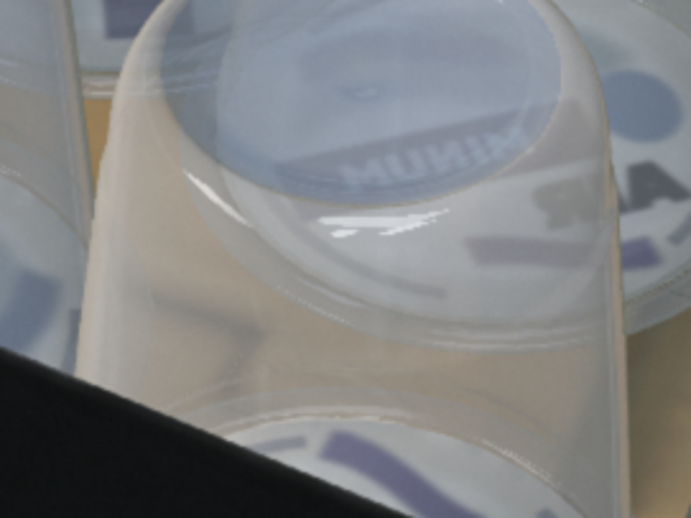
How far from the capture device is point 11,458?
0.185m

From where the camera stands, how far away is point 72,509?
0.606 feet

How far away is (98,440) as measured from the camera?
0.614ft

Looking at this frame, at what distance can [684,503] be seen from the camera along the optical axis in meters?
0.549

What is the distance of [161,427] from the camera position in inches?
7.42

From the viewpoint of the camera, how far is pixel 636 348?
0.566 m

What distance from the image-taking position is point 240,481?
0.188 meters

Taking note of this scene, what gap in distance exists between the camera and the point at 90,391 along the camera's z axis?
0.620ft
